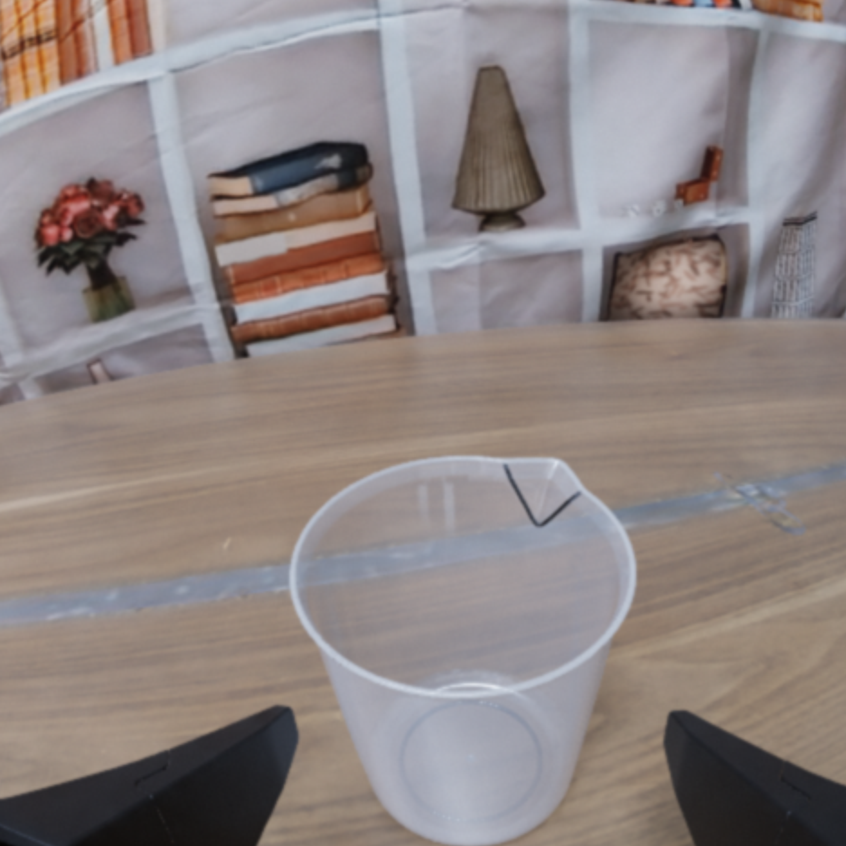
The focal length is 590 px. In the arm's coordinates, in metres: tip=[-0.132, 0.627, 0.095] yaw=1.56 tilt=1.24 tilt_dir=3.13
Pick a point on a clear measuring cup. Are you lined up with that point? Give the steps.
Clear measuring cup: at (501, 648)
Where the gripper would land if it went straight down: (480, 824)
Error right in the image ≈ 0.005 m
Error up in the image ≈ 0.056 m
Image right, in the arm's axes = (cos(yaw), sin(yaw)) = (cos(1.56), sin(1.56)) = (0.011, 1.000)
Image up, in the arm's axes = (-sin(yaw), cos(yaw)) = (-1.000, 0.011)
Move = error right * image right + error up * image up = 0.005 * (0.011, 1.000) + 0.056 * (-1.000, 0.011) = (-0.056, 0.006) m
Goal = tip + move = (-0.132, 0.627) + (-0.056, 0.006) = (-0.188, 0.633) m
Length of the move = sqrt((-0.056)^2 + 0.006^2) = 0.056 m
Lined up (within 0.02 m)? 0.056 >= 0.02, so no
